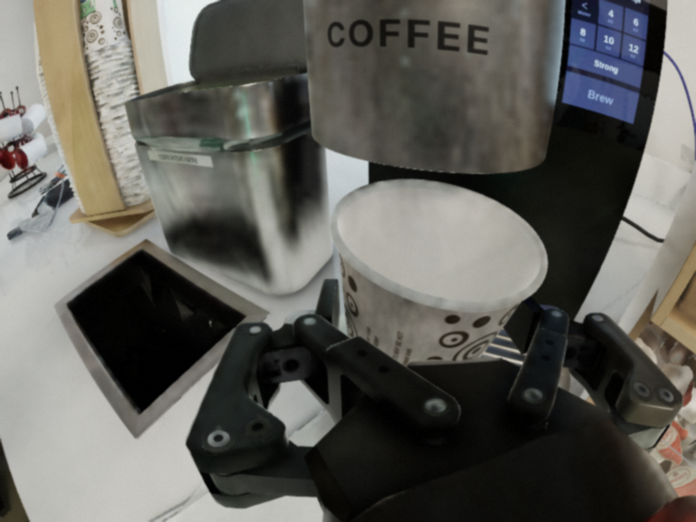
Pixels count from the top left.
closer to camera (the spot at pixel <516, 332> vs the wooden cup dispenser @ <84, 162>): spot at pixel <516, 332>
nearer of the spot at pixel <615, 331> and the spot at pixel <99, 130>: spot at pixel <615, 331>
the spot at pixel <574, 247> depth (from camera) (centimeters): 20.8
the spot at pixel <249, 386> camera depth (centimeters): 8.3
